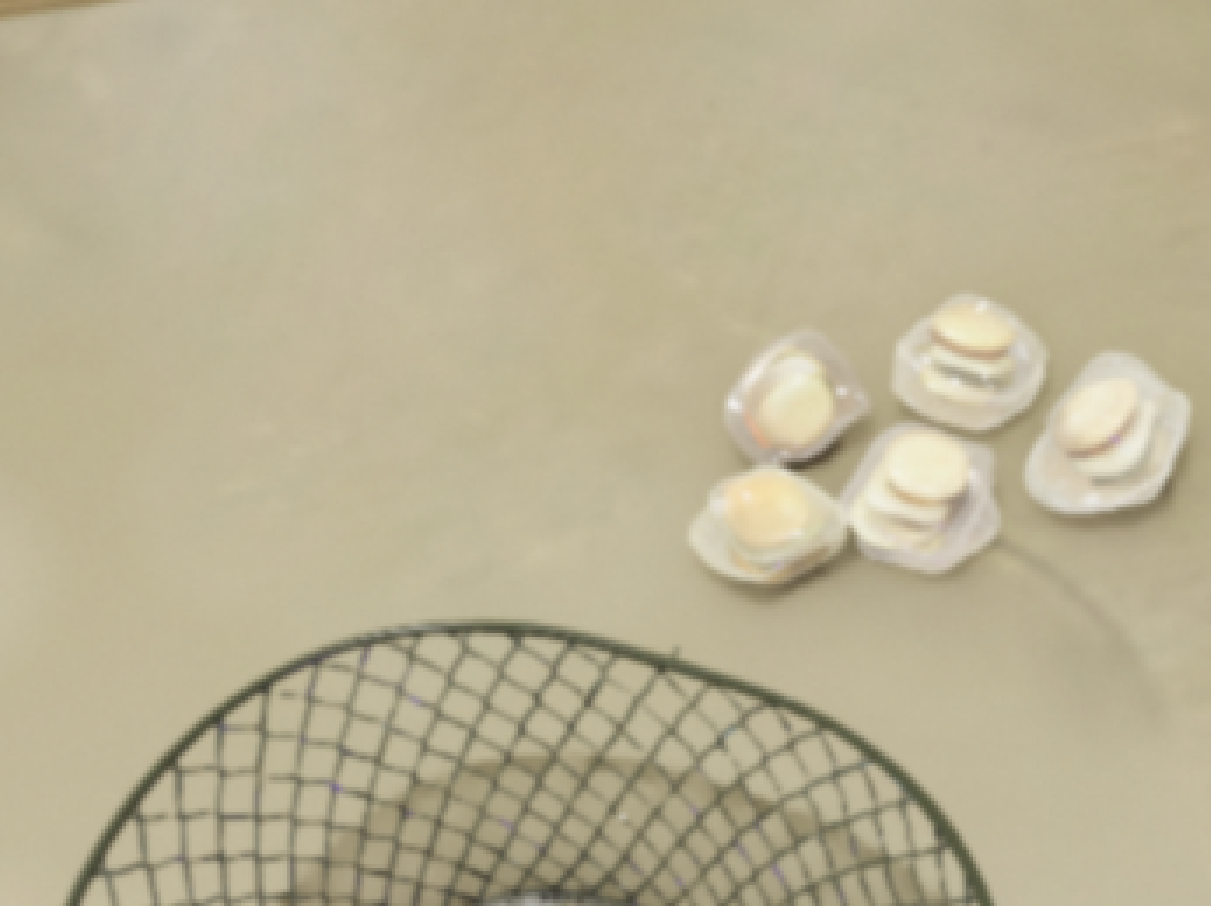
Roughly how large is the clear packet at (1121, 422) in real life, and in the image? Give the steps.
Actual span ~ 4.7 cm
Endpoints: (1073, 513), (1151, 368)
Apparent span = sqrt((1151 - 1073)**2 + (513 - 368)**2) = 165 px
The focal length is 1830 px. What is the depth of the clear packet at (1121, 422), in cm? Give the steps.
Distance = focal length * actual span / apparent span = 1830 * 4.7 / 165 = 52.1 cm
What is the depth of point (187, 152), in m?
0.71
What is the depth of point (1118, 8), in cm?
66.4
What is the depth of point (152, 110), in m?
0.72
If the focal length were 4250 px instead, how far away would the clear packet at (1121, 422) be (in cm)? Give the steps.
Distance = focal length * actual span / apparent span = 4250 * 4.7 / 165 = 121.1 cm
